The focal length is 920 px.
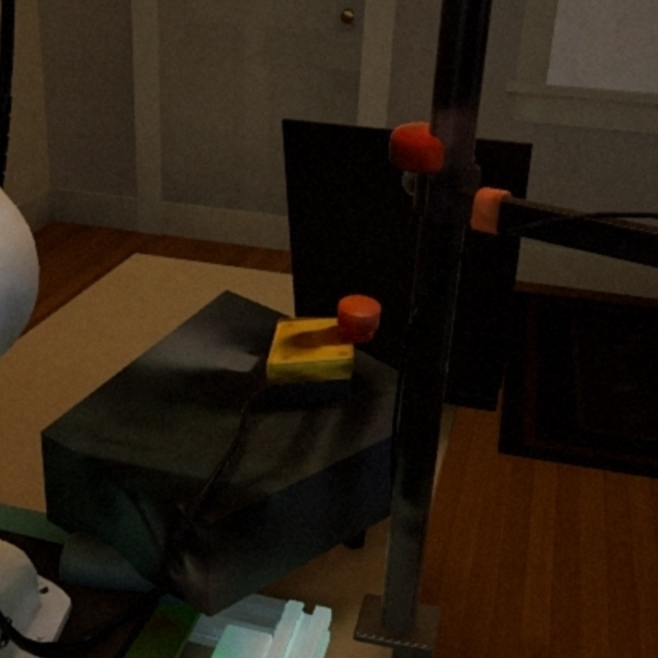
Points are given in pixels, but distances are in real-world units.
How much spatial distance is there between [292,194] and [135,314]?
449mm

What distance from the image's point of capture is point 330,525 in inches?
30.71

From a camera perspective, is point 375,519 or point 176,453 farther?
point 375,519

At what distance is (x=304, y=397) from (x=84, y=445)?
0.658 ft

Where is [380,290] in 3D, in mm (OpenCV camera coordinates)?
(61, -46, 1103)

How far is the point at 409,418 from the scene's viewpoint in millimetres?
713

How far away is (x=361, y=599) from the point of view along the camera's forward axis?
2.769 feet

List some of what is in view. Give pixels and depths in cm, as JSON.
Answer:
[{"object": "emergency stop box", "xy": [296, 348], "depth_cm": 83.7}]

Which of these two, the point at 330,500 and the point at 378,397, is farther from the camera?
the point at 378,397

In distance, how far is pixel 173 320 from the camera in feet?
4.518

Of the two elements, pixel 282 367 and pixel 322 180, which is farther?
pixel 322 180

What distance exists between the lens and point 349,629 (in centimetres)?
80.8

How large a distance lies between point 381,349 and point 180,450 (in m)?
0.456

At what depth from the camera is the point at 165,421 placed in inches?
31.29

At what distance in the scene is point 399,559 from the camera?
768 millimetres

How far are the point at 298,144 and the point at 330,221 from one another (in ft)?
0.334

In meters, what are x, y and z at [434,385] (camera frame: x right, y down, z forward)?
(0.080, 0.042, 0.698)

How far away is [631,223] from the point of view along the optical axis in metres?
0.571
